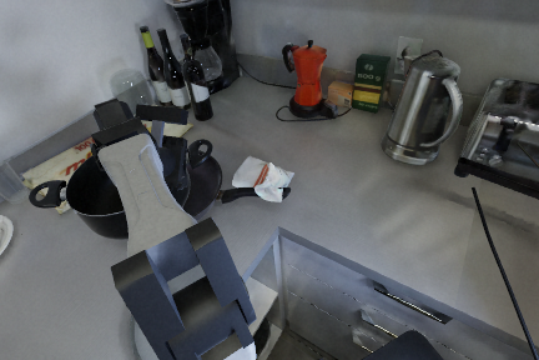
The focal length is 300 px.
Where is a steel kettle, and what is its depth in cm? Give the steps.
Location: (407, 135)
Edge pixels: (411, 164), (441, 56)
Apparent size = √((441 − 411)² + (164 − 56)²) = 112 px
Actual size ≈ 28.9 cm
Distance from the camera = focal length × actual size ÷ apparent size = 300 × 28.9 ÷ 112 = 77.4 cm
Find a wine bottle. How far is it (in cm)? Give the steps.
Location: (192, 83)
Edge pixels: (183, 33), (205, 121)
Apparent size = √((205 − 183)² + (121 − 33)²) = 91 px
Actual size ≈ 30.2 cm
Distance from the camera = focal length × actual size ÷ apparent size = 300 × 30.2 ÷ 91 = 99.6 cm
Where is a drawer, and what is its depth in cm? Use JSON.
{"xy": [379, 324], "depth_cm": 85.8}
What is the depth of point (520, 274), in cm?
61.9
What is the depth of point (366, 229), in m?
0.73
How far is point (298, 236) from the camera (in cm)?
73.9
